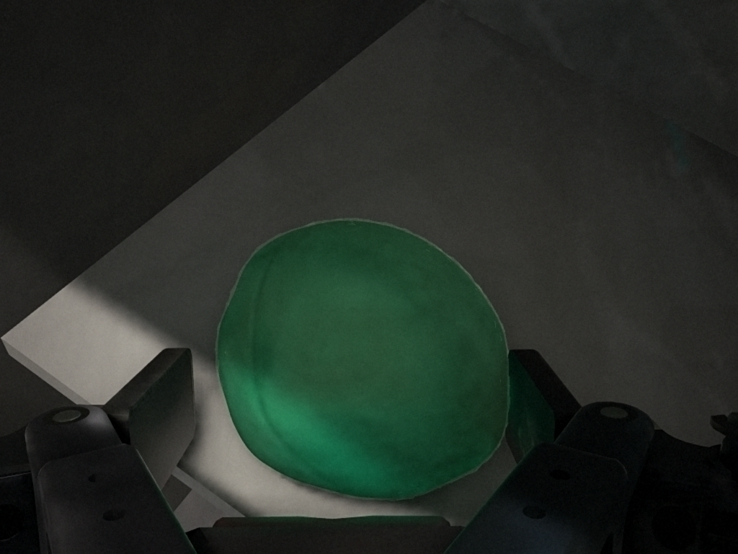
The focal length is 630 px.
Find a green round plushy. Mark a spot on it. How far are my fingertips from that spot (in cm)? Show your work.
Where the fingertips would meet: at (354, 379), depth ≈ 15.5 cm
Green round plushy: at (355, 400), depth ≈ 11.6 cm
Ahead = object depth - fingertip depth = 11.6 - 15.5 = -3.9 cm
Right of the fingertips ≈ 0.1 cm
Down from the fingertips ≈ -0.2 cm
Total distance = √(ahead² + right² + down²) = √((-3.9)² + 0.1² + (-0.2)²) = 3.9 cm
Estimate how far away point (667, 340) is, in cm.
21.1
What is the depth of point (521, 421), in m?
0.132
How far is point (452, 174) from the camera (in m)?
0.238
